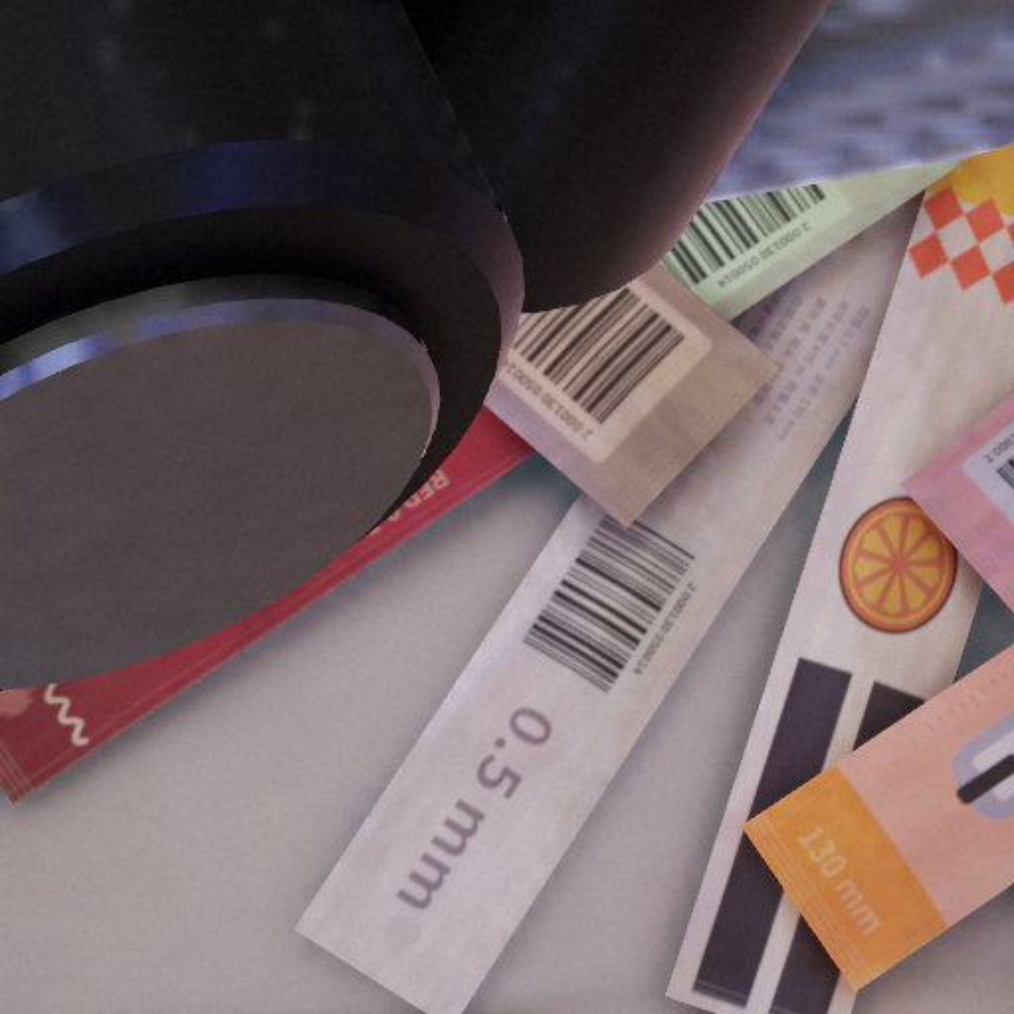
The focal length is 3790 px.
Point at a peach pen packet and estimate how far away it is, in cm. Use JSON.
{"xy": [900, 862], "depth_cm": 54.3}
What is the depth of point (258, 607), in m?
0.28
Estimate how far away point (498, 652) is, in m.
0.56
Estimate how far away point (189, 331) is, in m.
0.24
